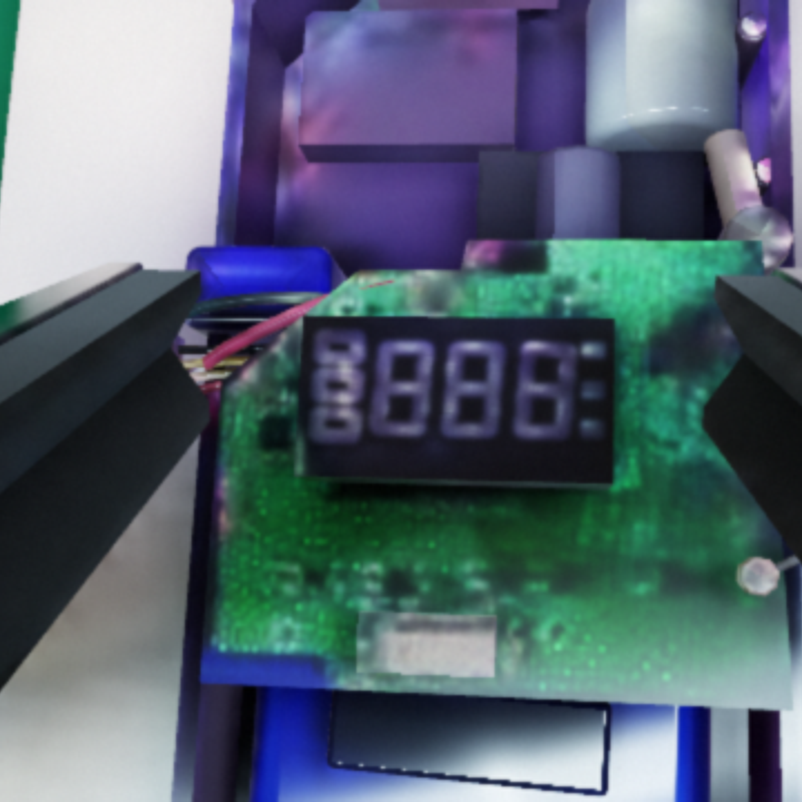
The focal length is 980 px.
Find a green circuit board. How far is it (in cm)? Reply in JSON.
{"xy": [526, 513], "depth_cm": 14.5}
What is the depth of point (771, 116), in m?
0.17
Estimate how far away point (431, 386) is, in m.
0.14
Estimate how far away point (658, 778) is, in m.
0.14
